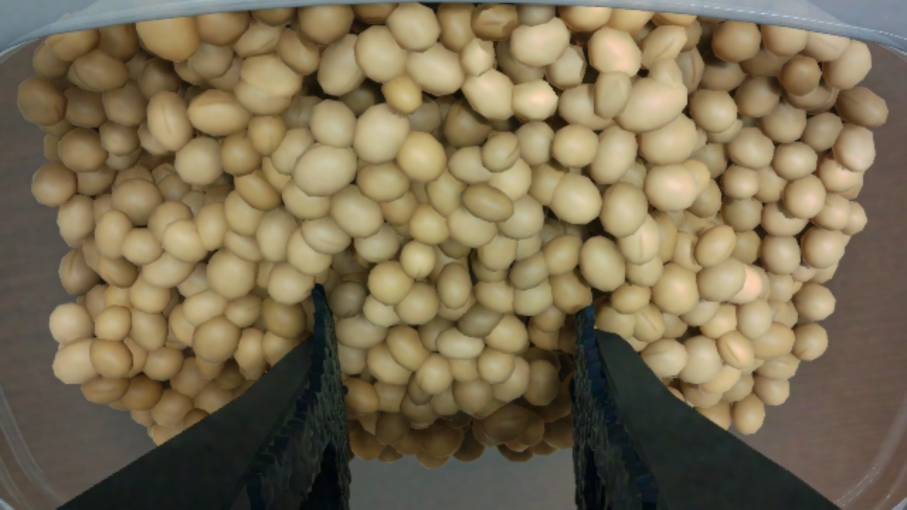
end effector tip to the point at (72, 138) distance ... 7 cm
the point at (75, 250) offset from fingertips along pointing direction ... 1 cm
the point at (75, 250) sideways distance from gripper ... left: 7 cm
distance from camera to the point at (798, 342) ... 18 cm
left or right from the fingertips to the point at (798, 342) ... right
